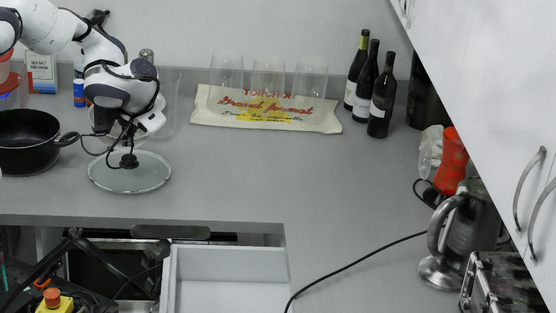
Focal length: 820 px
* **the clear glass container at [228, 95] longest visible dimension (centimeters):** 24
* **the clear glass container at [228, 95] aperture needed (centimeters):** 11
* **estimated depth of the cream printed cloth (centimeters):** 281
